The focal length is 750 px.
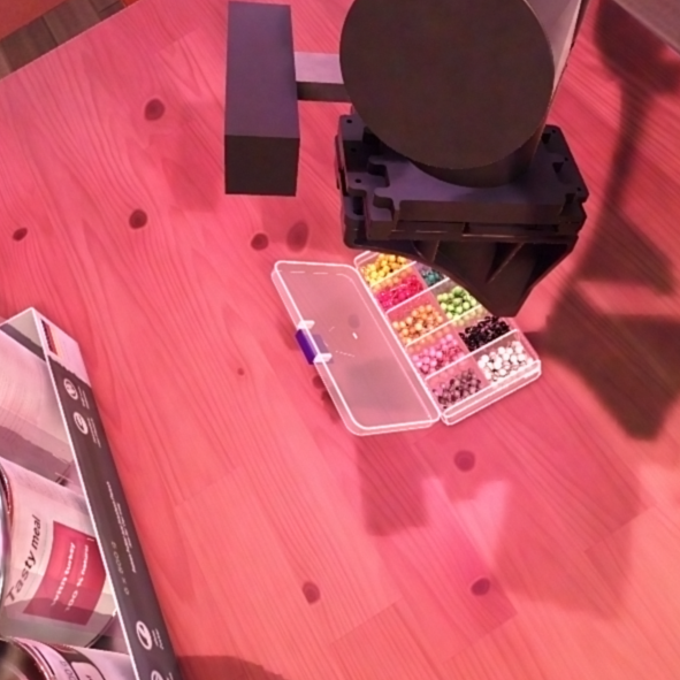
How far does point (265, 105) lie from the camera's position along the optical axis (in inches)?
10.19

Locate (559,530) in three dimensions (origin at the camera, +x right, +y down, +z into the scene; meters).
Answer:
(0.117, 0.102, 0.400)

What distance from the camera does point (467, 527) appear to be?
412 millimetres

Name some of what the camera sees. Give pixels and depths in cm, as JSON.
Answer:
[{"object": "clear compartment box", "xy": [373, 357], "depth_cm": 43.7}]

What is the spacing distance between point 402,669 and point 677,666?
13.4cm

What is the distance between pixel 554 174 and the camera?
0.998 feet

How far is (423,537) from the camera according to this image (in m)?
0.42

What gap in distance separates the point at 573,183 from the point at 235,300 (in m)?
0.27

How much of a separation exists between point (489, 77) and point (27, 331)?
1.326 ft

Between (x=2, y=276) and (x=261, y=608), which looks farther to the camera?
(x=2, y=276)

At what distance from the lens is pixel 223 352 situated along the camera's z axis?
0.50 metres

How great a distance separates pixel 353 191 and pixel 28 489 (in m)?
0.22

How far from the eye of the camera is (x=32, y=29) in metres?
1.97

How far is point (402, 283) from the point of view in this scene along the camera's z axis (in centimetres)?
47.8

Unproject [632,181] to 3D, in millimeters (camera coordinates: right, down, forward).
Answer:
(189, -103, 482)

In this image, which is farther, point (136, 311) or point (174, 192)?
point (174, 192)

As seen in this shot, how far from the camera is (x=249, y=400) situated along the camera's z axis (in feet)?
1.58

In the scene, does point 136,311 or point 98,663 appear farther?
point 136,311
